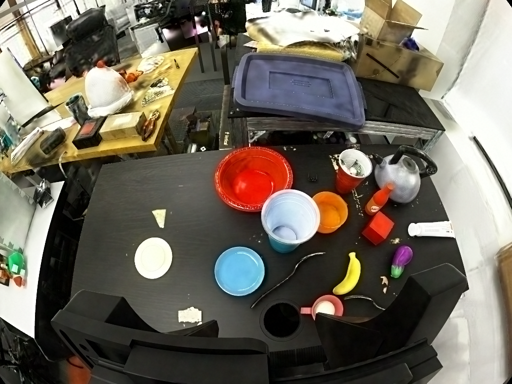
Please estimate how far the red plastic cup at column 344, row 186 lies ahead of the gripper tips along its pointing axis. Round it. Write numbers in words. Thirty-four centimetres.
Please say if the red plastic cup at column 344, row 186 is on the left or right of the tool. Right.
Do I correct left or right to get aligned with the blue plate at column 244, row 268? Left.
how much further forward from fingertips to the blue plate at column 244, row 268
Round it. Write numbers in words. Twenty-five centimetres.
